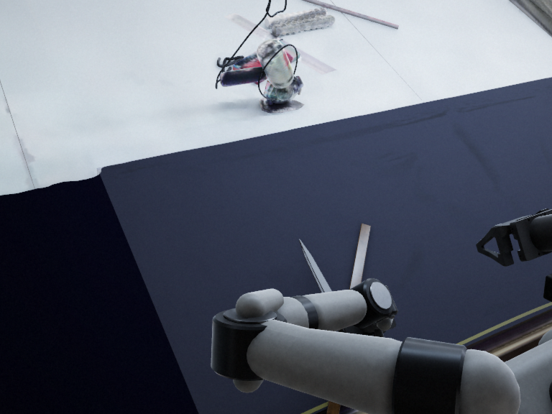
Between the long wooden ruler located at column 361, row 260 and the translucent flat strip located at column 320, row 69, the one more in the foreground is the long wooden ruler.
The translucent flat strip located at column 320, row 69 and the long wooden ruler located at column 361, row 260 sit about 76 cm from each other.
The distance from the camera to the ribbed rod located at column 323, row 19 is 202 cm.
